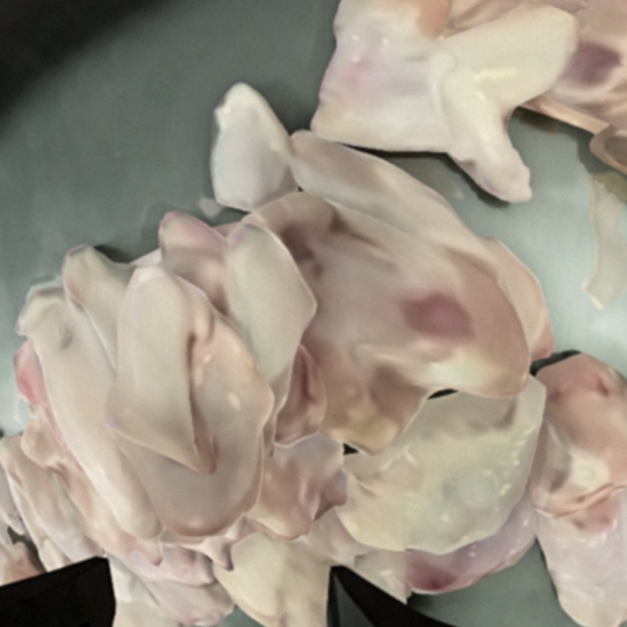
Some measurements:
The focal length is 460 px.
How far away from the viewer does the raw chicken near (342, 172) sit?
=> It's about 0.170m away.
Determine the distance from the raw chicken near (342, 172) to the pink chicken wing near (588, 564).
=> That's roughly 0.185m.
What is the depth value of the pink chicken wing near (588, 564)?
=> 0.145m or so.
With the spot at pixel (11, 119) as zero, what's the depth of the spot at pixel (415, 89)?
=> Close to -0.108m.
